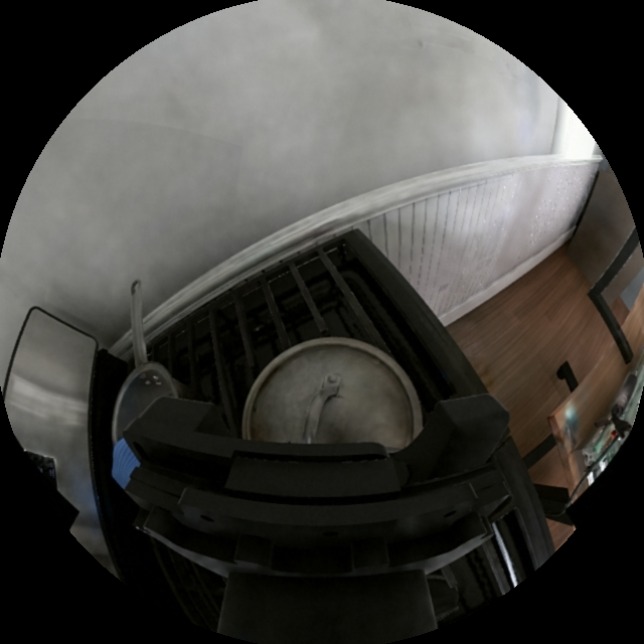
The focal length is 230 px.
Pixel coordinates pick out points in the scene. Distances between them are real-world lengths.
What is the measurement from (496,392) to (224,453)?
1.346 m

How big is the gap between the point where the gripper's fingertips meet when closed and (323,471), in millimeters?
126

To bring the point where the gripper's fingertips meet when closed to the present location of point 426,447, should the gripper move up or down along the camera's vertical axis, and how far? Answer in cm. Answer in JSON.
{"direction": "up", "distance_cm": 5.2}

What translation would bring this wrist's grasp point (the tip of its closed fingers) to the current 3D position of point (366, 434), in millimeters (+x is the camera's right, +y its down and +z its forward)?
(41, 19, 50)

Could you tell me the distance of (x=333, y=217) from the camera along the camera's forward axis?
0.417 metres

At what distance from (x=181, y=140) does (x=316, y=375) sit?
388mm

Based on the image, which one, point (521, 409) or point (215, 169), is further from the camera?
point (521, 409)

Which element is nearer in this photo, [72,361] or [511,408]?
[72,361]

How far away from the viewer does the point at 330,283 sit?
0.362m

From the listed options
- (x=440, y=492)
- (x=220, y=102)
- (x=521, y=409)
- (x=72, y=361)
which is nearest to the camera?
(x=440, y=492)

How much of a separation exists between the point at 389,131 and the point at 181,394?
535 mm

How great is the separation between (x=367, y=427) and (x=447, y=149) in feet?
1.924

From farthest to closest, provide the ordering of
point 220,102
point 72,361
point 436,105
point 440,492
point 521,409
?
point 521,409, point 436,105, point 72,361, point 220,102, point 440,492

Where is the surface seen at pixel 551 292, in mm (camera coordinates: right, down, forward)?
(1702, -220, 1042)

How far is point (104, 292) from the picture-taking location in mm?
324

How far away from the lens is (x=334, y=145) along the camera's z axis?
1.025ft

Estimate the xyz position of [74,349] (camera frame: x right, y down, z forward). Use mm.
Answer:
(-451, 50, 231)

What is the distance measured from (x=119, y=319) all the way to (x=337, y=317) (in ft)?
1.691

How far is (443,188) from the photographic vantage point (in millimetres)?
439

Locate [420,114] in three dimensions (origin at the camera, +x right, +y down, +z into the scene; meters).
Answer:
(0.196, -0.415, 0.284)

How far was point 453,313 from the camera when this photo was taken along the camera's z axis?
1079 mm

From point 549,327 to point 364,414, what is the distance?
1.645m

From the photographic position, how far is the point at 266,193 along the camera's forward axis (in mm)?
347

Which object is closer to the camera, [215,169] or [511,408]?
[215,169]

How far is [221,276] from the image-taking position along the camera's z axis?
422mm

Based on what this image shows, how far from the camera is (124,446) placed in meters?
0.176

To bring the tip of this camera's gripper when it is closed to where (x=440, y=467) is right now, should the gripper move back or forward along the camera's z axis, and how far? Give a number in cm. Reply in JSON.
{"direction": "back", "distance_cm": 9.9}
